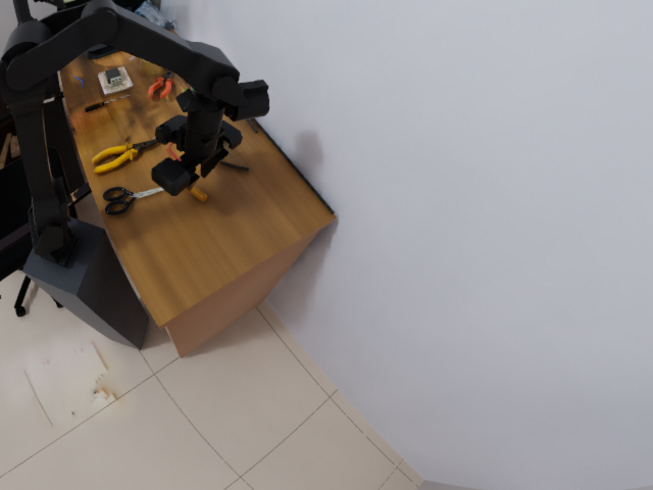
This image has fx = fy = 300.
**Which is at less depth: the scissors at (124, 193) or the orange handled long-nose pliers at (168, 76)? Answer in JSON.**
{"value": "scissors"}

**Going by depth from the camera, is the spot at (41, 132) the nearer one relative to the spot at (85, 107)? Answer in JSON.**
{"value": true}

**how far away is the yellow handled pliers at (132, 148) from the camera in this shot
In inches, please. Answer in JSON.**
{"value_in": 20.7}

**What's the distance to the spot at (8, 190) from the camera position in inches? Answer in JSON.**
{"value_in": 21.5}

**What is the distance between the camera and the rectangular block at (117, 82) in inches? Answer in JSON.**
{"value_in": 22.9}

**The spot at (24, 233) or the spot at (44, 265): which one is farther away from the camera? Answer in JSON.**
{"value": "spot at (24, 233)"}

